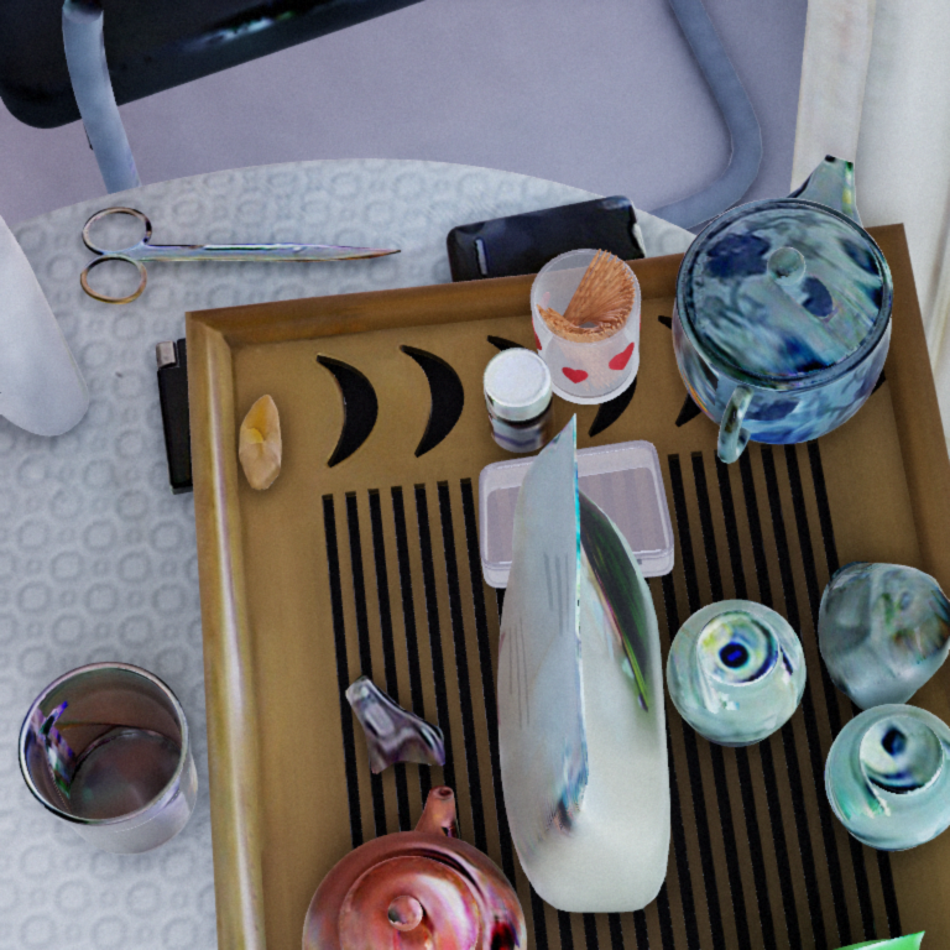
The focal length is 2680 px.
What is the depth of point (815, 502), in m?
1.15
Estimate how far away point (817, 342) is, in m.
1.09
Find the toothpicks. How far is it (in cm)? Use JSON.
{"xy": [606, 292], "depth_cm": 114.3}
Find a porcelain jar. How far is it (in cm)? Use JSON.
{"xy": [864, 791], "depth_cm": 104.2}
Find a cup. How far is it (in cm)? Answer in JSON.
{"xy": [100, 778], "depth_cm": 118.1}
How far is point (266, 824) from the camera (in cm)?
110.9
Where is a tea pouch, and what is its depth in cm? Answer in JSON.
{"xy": [609, 755], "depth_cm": 97.5}
